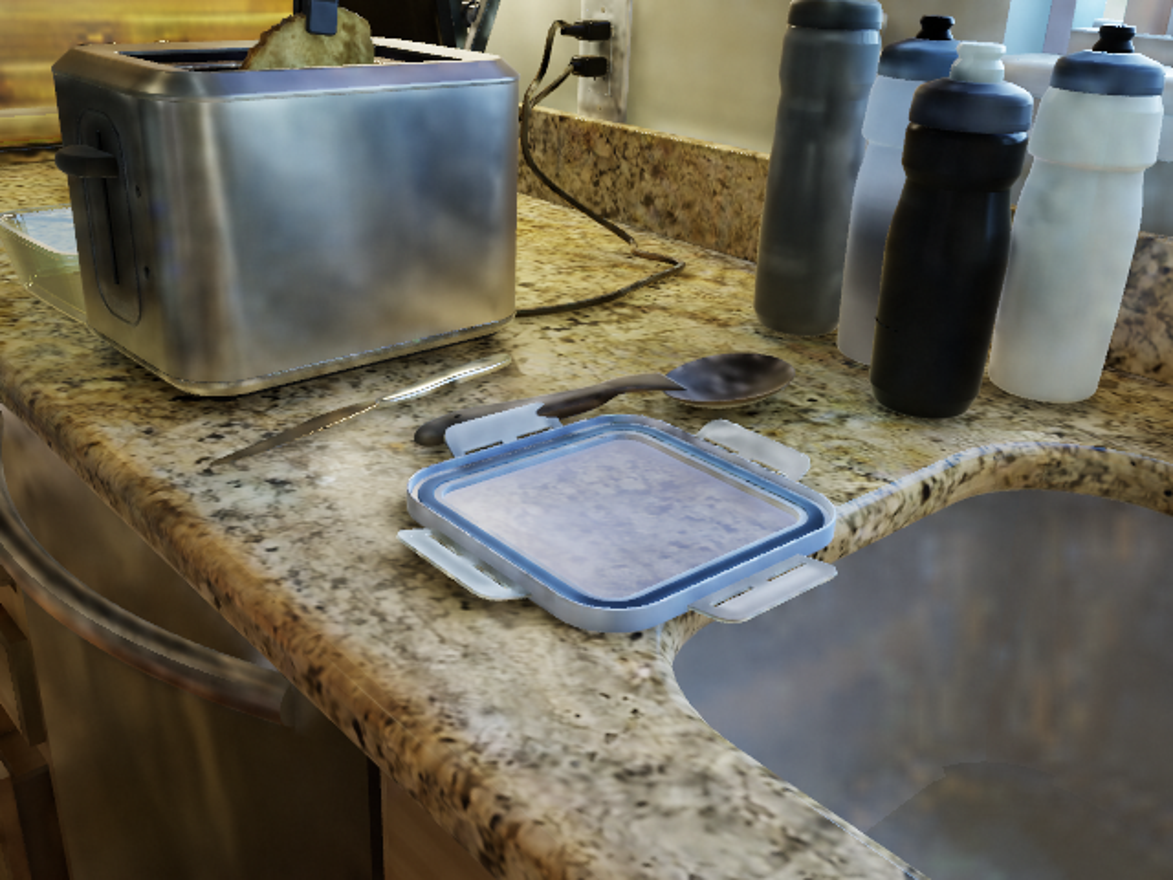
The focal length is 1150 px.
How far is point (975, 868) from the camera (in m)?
0.715
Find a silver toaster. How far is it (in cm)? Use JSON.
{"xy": [197, 255], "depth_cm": 64.9}
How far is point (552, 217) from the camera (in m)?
1.212
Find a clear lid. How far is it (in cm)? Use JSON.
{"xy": [602, 510], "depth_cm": 59.0}
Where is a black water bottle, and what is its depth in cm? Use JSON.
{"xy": [917, 303], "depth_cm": 69.9}
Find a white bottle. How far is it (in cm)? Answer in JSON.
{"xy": [1058, 263], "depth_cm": 72.8}
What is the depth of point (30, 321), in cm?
83.4
